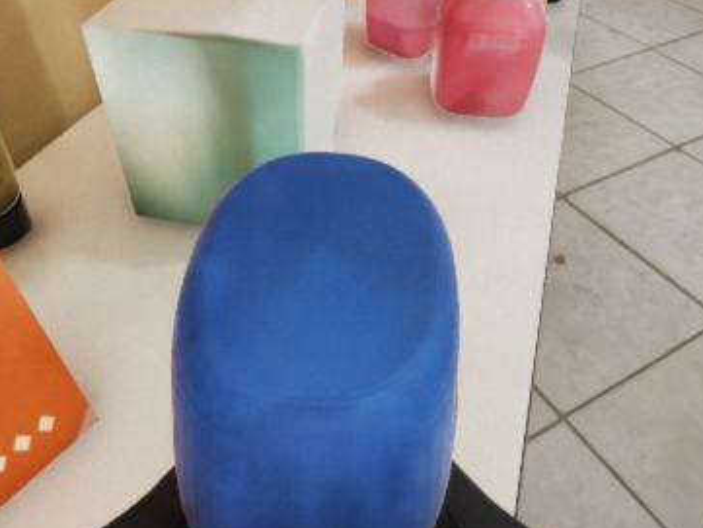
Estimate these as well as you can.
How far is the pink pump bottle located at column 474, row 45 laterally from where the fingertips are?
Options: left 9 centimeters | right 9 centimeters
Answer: right 9 centimeters
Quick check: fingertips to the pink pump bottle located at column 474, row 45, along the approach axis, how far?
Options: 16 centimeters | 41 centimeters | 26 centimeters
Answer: 26 centimeters
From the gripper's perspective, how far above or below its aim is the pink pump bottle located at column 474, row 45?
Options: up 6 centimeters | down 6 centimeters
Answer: up 6 centimeters
